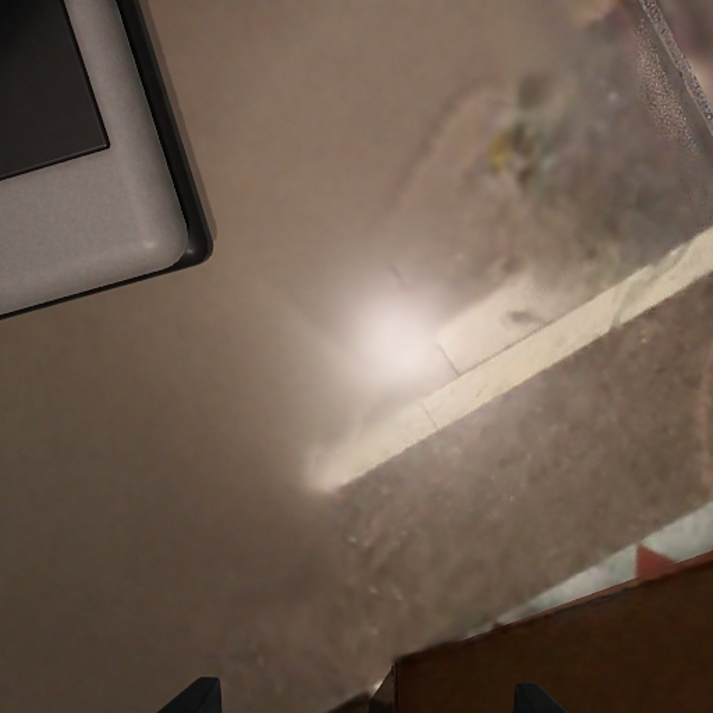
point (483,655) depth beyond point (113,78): 0.268 m
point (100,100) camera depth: 0.789 m
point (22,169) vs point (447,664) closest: Point (22,169)
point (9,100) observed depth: 0.785 m
